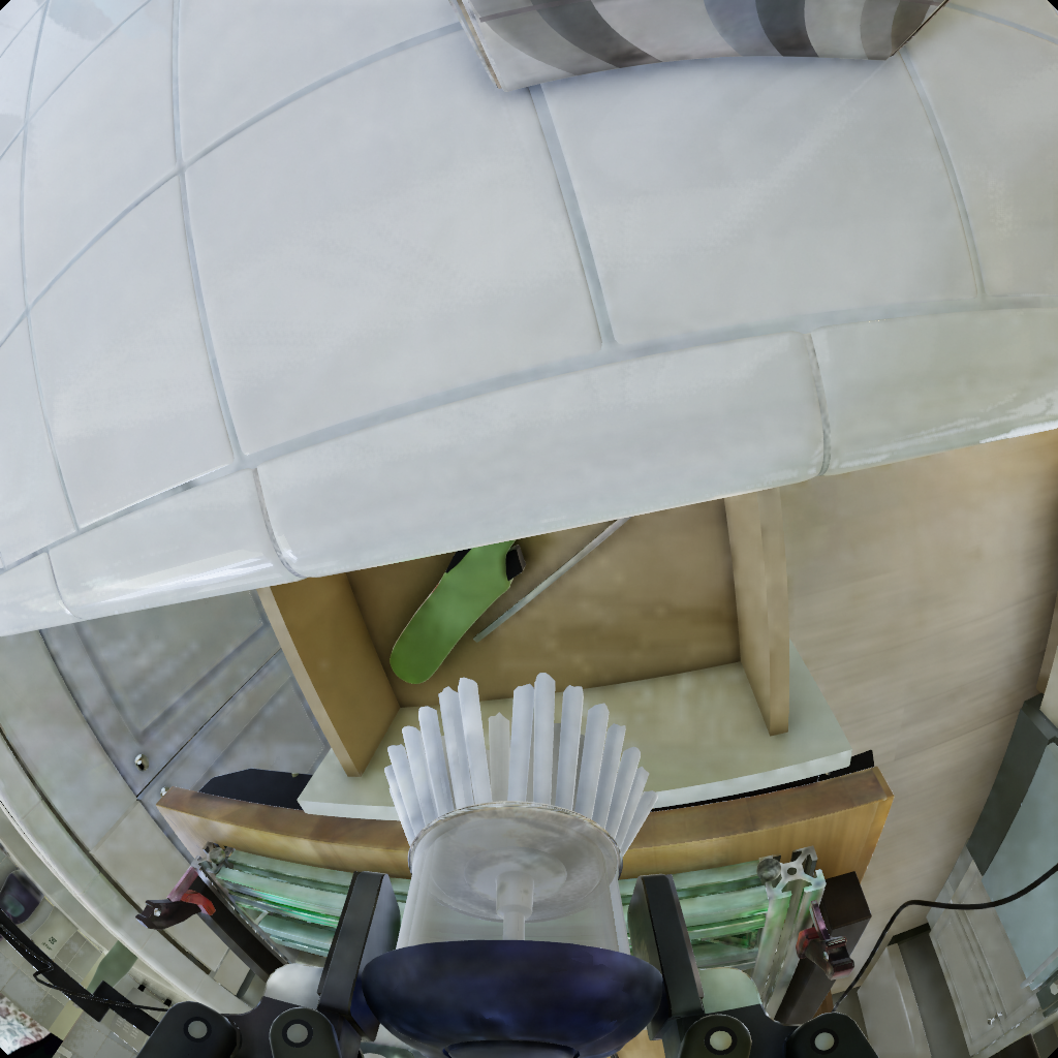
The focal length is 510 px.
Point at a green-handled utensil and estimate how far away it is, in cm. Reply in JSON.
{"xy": [446, 621], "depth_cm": 31.9}
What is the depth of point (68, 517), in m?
0.159
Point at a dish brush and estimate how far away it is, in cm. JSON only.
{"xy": [516, 837], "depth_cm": 8.9}
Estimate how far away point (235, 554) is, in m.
0.145
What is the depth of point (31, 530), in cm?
16.7
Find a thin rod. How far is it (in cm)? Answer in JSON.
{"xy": [595, 541], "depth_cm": 30.7}
